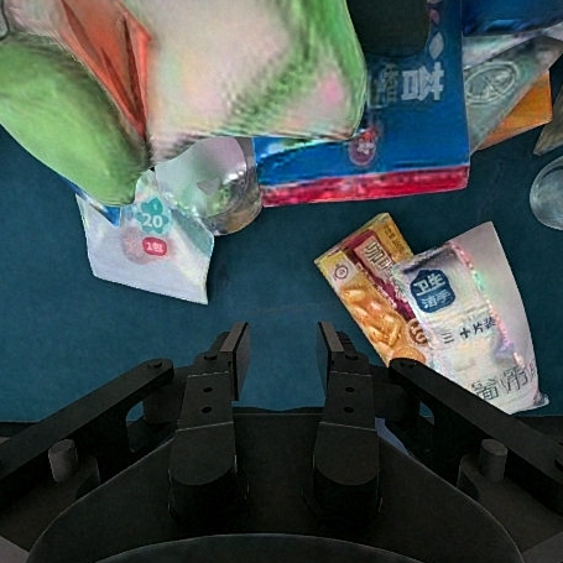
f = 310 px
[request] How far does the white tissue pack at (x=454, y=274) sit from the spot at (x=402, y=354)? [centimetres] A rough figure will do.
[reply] About 9 centimeters.
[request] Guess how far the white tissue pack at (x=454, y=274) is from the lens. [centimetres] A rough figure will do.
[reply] About 24 centimeters.
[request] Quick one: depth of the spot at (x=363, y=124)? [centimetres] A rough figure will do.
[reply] About 18 centimeters.
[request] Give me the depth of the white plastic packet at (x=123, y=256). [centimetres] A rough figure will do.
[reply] About 27 centimeters.
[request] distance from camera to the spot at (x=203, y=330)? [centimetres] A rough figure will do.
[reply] About 31 centimeters.
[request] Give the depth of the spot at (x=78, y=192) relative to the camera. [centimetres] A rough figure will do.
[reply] About 25 centimeters.
